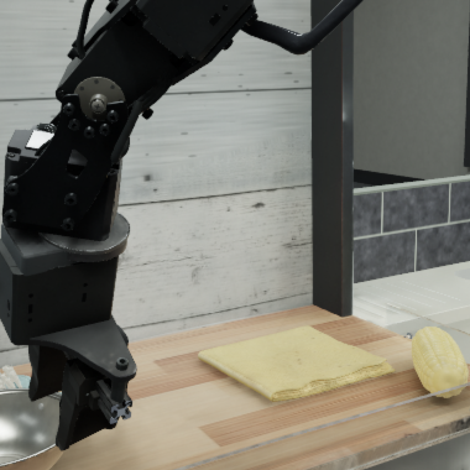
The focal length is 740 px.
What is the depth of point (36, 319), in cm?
31.6
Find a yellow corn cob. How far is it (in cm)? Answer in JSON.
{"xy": [447, 369], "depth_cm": 48.5}
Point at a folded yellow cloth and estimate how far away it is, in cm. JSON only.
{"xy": [290, 372], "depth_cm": 53.7}
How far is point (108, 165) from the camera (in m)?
0.285
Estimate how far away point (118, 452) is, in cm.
44.4
